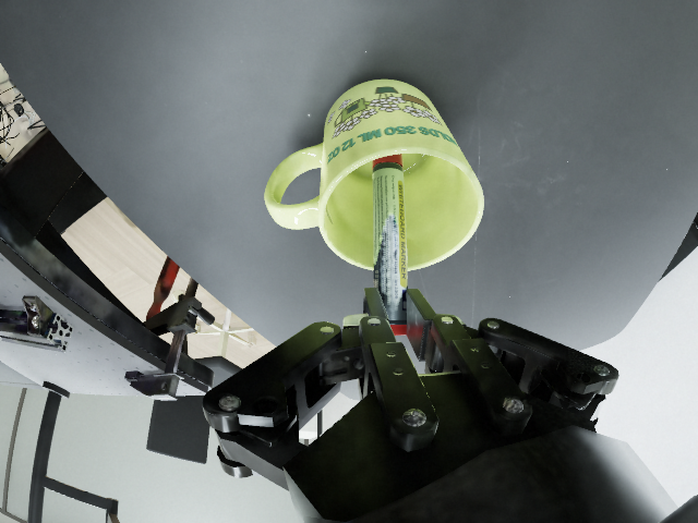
Along the viewing direction, how far away is the marker at <388, 217>, in inches? Return JSON.
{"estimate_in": 6.5}

For the log: distance between the marker at <388, 217> and the yellow green cup at <431, 163>, in inches? Return JSON.
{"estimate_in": 3.4}

For this image, determine the depth of the yellow green cup at <431, 163>. Use inches. Return JSON.
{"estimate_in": 8.9}

What depth does the camera see the surface at <366, 137> at, in inches? Return JSON.
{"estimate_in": 5.6}

Need to know the nearer one: the surface at <461, 349> or the surface at <179, 70>. Return JSON.
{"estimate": "surface at <461, 349>"}

How far away from the viewer does the surface at <606, 406> sit, in inches? Return JSON.
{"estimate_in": 28.8}

Quick one: depth of the surface at <192, 31>, in inches? Return JSON.
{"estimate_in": 6.0}

How long would a straight line from the surface at <179, 70> to the surface at <387, 394> be, in inches? Return JSON.
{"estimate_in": 8.9}

